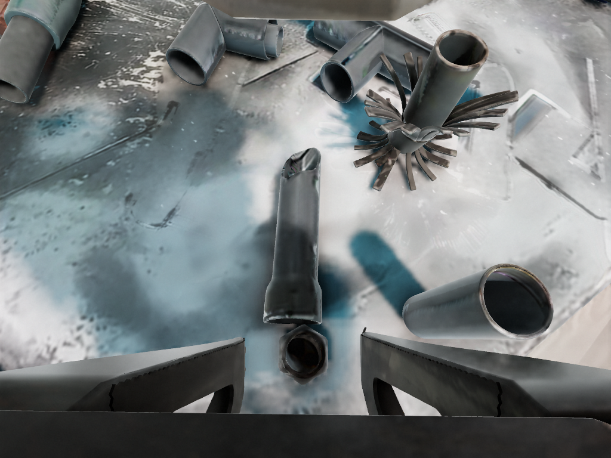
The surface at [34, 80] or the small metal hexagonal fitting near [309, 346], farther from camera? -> the surface at [34, 80]
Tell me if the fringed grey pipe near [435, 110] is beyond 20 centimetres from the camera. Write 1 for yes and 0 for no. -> 0
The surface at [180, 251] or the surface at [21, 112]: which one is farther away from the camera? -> the surface at [21, 112]
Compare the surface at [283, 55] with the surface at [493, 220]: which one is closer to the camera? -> the surface at [493, 220]
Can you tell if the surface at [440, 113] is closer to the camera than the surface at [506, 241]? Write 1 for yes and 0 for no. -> 1
